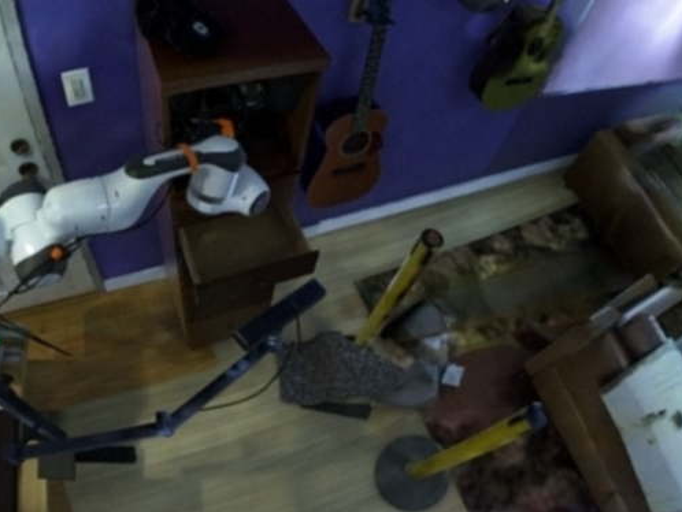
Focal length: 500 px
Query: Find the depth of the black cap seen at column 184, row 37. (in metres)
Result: Around 0.87 m.
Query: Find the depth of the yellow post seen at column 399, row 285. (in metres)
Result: Around 1.61 m.
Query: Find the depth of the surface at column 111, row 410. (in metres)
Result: Around 1.88 m.
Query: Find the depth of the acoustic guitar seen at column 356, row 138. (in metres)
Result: Around 1.80 m.
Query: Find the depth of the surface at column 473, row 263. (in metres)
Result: Around 2.69 m.
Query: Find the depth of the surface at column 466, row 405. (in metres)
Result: Around 2.25 m.
